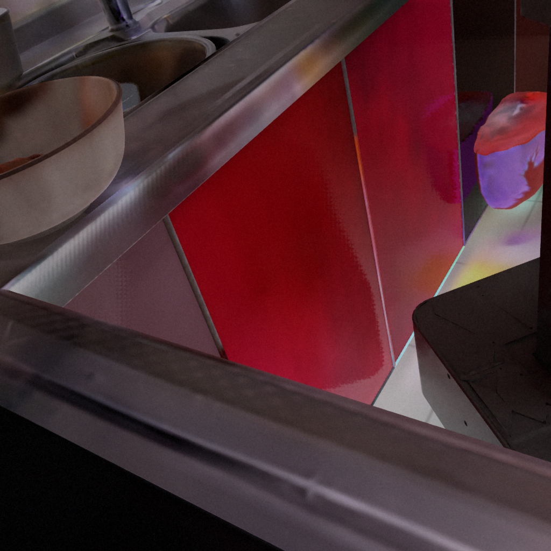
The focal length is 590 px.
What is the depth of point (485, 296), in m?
1.012
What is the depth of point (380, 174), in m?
0.923
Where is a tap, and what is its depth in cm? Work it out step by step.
Location: (113, 8)
Opposite edges: (106, 18), (130, 10)
Span in pixels = √((130 - 106)² + (18 - 10)²) = 25 px
Real span ≈ 4.1 cm
Distance = focal length × real span / span in pixels = 590 × 4.1 / 25 = 96.8 cm
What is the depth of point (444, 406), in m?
1.001
